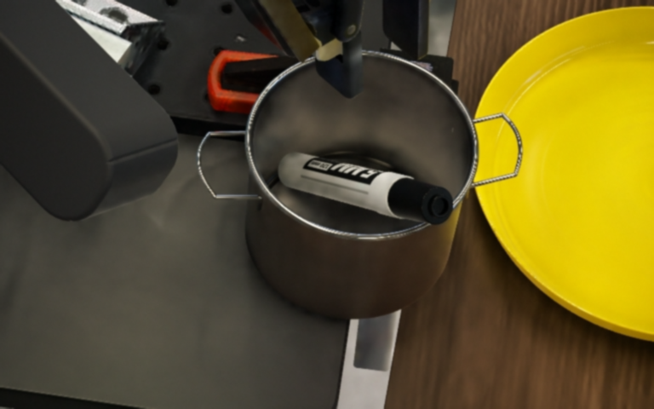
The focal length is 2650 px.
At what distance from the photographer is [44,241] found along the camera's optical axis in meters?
1.132

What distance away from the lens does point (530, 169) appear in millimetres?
1204

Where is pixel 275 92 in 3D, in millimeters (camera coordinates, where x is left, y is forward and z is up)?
(21, 1103, 47)

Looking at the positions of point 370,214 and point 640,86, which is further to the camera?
point 640,86

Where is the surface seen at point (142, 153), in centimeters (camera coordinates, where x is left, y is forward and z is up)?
(4.8, 69.6, 1.3)

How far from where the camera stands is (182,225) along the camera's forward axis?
1.142 meters

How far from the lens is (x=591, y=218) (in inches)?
46.79

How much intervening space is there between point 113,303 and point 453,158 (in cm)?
15.6

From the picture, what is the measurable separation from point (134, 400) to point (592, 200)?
23.8 cm

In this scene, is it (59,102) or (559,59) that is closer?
(59,102)

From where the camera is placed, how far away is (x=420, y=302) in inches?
45.84

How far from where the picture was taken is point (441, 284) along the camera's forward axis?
1.170 meters

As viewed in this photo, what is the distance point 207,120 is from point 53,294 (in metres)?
0.106

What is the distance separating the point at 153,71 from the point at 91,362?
0.478ft

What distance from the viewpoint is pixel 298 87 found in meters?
1.116

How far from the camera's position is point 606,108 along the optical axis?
4.020 feet

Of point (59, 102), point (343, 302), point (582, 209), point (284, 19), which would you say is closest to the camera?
point (59, 102)

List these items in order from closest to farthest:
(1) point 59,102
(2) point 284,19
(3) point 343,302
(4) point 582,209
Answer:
(1) point 59,102 < (2) point 284,19 < (3) point 343,302 < (4) point 582,209

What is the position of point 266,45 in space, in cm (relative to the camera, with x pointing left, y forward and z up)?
(2.7, 118.4, 7.1)

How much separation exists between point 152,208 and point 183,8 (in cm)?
10.2

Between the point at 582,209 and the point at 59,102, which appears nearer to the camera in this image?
the point at 59,102

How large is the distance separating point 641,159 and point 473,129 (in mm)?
141

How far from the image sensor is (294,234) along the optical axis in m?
1.078
